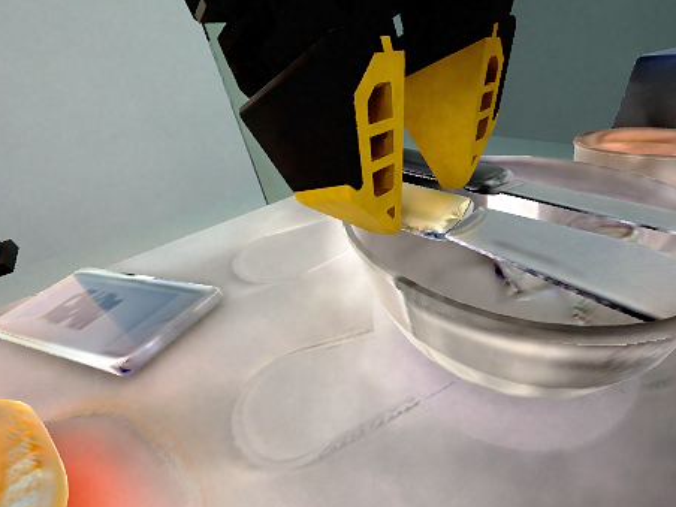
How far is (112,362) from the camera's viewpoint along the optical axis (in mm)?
208

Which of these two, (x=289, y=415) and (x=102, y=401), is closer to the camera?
(x=289, y=415)

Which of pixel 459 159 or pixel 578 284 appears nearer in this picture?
pixel 578 284

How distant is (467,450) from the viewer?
12.0 centimetres

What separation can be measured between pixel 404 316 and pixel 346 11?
99 millimetres

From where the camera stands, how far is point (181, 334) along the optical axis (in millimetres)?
235

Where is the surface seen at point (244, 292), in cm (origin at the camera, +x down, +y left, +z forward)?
(3.4, 7.1, 26.3)

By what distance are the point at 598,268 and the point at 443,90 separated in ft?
0.322

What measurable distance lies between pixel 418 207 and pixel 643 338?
92 millimetres

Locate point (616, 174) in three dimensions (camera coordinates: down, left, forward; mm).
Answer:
(-51, -181, 148)

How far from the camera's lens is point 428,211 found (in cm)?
12.3

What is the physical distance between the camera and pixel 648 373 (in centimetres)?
12.1

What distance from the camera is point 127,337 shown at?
0.227 m

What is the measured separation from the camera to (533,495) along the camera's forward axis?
3.92 inches

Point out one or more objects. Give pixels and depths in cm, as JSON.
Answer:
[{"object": "black-handled knife", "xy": [660, 222], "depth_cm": 10.0}, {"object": "flat rectangular slab", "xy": [120, 328], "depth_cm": 23.7}, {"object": "yellow-handled knife", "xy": [513, 238], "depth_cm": 10.7}]

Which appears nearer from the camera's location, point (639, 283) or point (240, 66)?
point (639, 283)

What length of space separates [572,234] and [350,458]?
0.472 ft

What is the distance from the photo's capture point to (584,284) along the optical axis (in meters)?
0.080
